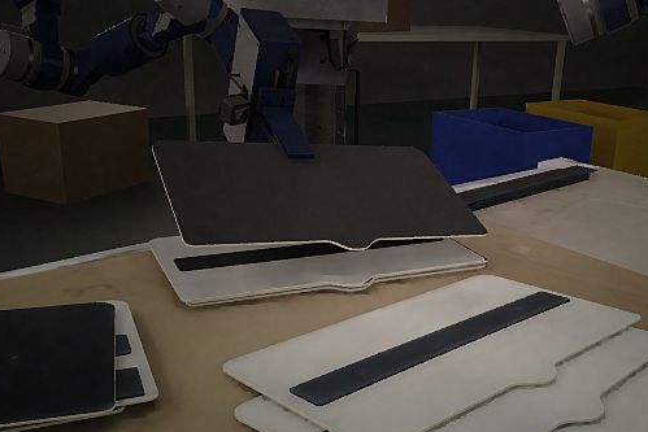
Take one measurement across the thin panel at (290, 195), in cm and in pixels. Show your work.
True span ≈ 28.1 cm
Endpoints: (166, 193), (462, 198)
Span in the image = sqrt((462 - 166)^2 + (198 - 193)^2) = 296 px
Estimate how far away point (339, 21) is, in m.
1.160
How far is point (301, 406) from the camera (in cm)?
45.2
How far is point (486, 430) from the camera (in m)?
0.430
